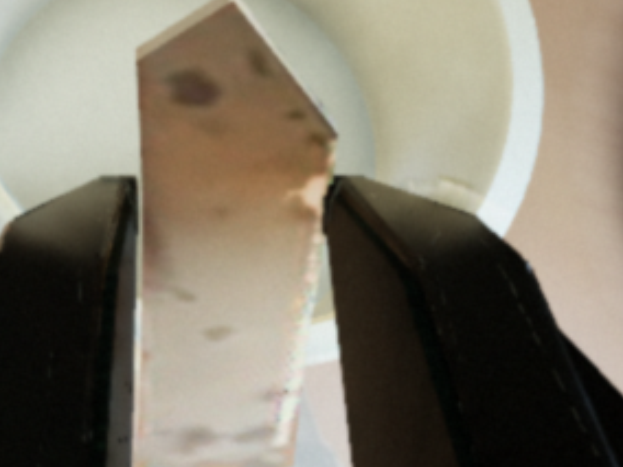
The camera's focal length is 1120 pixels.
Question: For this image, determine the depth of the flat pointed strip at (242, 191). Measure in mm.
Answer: Looks like 99 millimeters.

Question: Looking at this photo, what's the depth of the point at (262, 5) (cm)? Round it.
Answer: It's about 25 centimeters away.

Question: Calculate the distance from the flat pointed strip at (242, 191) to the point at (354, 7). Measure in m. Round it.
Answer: Looks like 0.14 meters.

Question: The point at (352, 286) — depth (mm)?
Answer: About 89 millimeters.

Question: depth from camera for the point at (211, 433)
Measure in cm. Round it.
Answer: Somewhere near 14 centimeters.

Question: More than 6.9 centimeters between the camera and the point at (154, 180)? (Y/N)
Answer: Y

